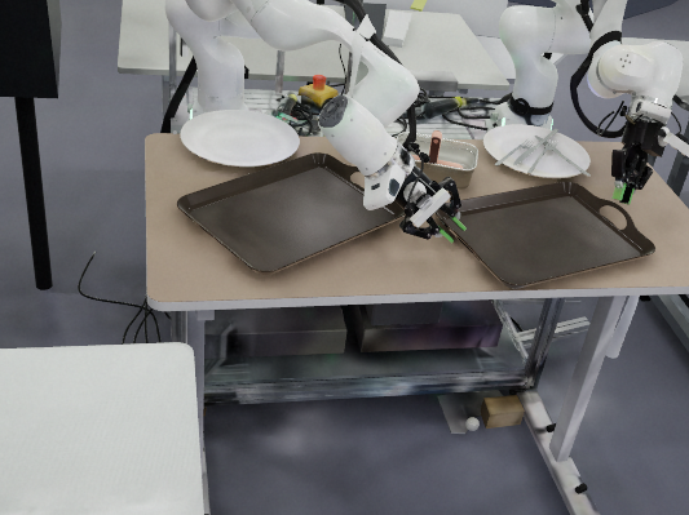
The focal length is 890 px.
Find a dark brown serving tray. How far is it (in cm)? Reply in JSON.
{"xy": [559, 218], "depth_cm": 191.5}
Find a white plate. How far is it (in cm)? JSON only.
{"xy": [213, 136], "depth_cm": 197.9}
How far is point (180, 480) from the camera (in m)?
1.20
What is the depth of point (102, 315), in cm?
278.3
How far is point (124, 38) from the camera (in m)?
2.70
